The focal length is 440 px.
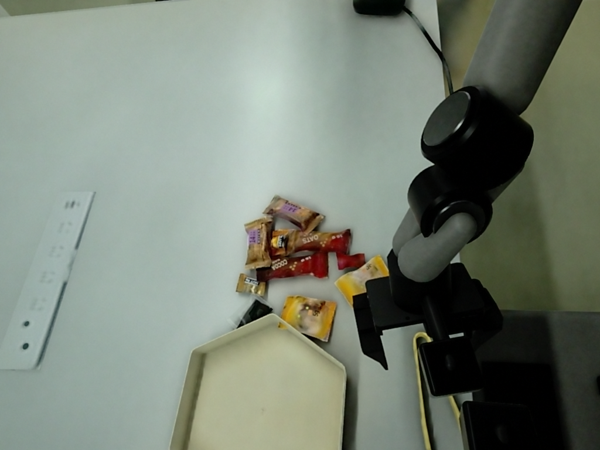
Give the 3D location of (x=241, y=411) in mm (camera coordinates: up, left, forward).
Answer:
(-231, 73, 550)

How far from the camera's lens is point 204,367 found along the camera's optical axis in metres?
0.583

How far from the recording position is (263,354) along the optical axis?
57.7 cm

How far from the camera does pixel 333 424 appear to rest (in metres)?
0.525

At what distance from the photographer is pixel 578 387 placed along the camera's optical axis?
3.272ft

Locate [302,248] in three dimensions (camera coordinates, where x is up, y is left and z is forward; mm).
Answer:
(-33, -3, 629)

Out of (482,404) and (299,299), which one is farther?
(299,299)

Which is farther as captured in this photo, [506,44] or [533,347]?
[533,347]

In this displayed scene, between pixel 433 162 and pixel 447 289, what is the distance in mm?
130

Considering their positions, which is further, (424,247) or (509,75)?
(424,247)

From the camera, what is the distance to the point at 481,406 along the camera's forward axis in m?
0.288

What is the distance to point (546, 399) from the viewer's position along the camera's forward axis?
0.992m

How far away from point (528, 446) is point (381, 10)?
75.3 cm

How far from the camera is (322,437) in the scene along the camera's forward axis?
0.521m

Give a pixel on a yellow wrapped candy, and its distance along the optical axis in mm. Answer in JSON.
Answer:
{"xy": [316, 321], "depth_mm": 562}

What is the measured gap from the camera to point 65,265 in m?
0.695

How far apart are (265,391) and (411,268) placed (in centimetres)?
28.2

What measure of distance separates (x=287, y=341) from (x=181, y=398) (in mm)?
146
